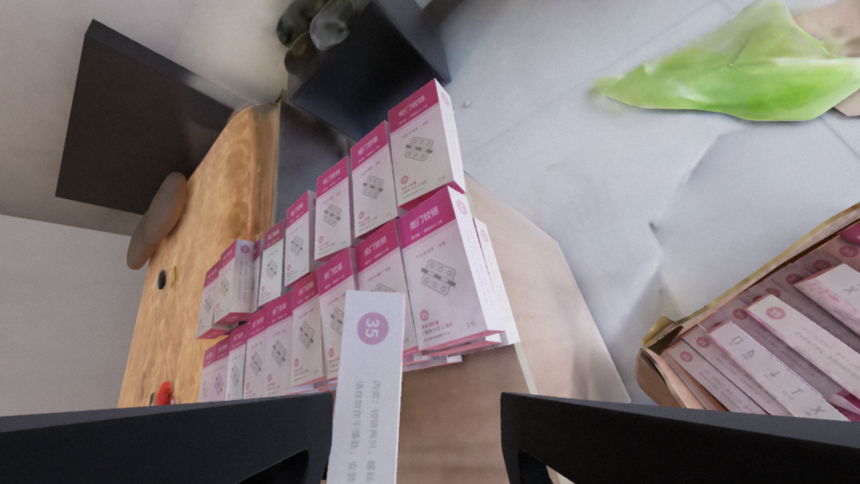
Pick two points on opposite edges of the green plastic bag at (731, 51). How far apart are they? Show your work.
Actual span ≈ 20.5 cm
Edge pixels: (731, 16), (731, 115)
Span in the image = 115 - 16 = 99 px
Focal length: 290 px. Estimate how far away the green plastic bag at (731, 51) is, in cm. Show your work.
Depth = focal length × actual span / span in the image = 290 × 20.5 / 99 = 60.1 cm
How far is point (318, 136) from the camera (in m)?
1.41
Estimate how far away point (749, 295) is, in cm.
39.0
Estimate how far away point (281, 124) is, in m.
1.25
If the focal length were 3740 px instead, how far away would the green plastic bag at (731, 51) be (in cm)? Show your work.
Depth = focal length × actual span / span in the image = 3740 × 20.5 / 99 = 774.4 cm
